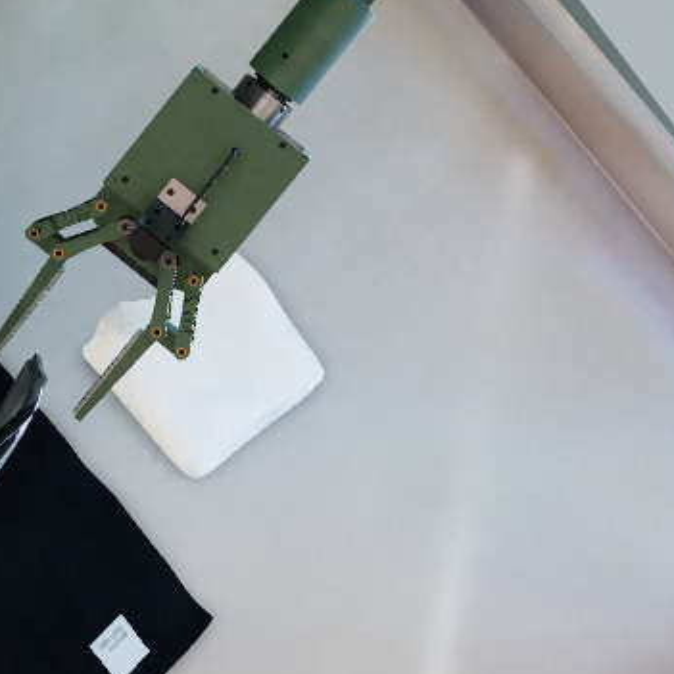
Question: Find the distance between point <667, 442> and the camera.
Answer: Approx. 2.04 m

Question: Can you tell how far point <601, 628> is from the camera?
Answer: Approx. 1.94 m

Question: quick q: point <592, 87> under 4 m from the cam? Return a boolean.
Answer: True

